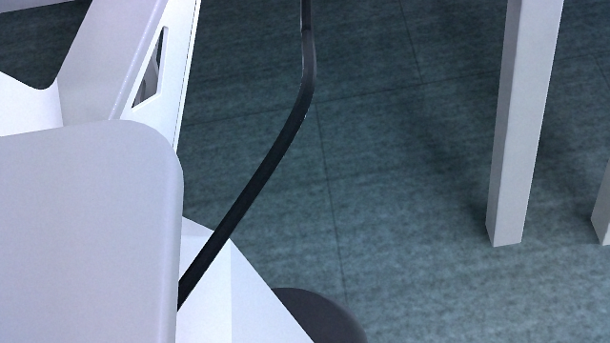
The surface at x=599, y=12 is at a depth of 1.39 m.
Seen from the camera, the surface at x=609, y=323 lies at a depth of 1.04 m.
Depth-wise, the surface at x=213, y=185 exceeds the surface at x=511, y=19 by 0.48 m.
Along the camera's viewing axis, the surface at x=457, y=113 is 1.30 m out.
